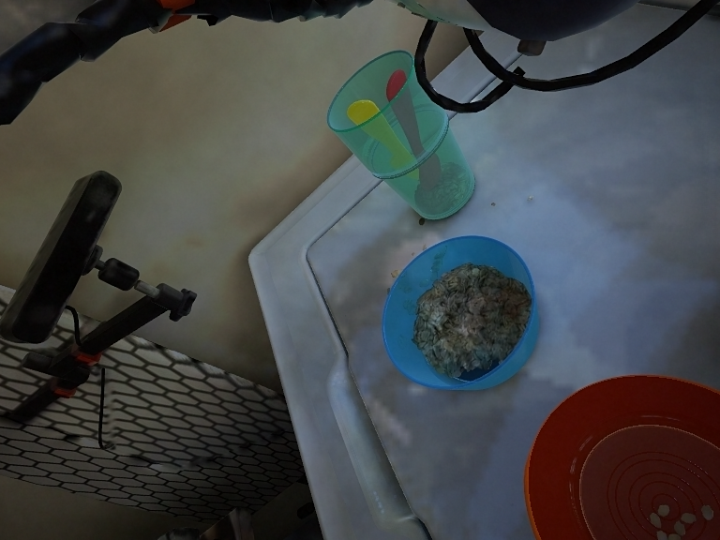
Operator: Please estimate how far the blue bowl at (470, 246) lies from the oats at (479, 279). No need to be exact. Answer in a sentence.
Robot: It's about 3 centimeters.
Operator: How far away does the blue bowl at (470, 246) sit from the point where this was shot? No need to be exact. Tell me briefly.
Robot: Roughly 34 centimeters.
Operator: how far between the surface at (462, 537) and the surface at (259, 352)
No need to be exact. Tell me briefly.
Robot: Close to 62 centimeters.
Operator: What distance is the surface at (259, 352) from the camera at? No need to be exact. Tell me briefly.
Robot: 84 centimeters or so.
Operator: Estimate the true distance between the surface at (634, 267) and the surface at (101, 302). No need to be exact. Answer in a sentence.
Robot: The distance is about 68 centimeters.
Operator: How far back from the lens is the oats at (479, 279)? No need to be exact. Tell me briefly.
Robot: About 34 centimeters.
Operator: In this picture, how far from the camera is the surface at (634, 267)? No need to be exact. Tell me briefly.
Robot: 29 centimeters or so.
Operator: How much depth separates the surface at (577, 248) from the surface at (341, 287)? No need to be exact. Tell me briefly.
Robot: Looks like 14 centimeters.
